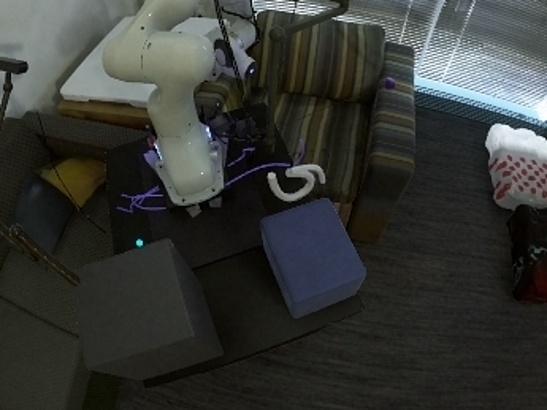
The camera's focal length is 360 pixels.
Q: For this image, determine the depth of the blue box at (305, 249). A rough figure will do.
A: 0.7 metres
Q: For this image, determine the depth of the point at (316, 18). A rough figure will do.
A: 0.9 metres
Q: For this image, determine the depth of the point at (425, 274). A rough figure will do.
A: 1.6 metres
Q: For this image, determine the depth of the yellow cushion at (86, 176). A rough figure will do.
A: 1.2 metres
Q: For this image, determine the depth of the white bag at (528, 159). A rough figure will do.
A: 1.7 metres
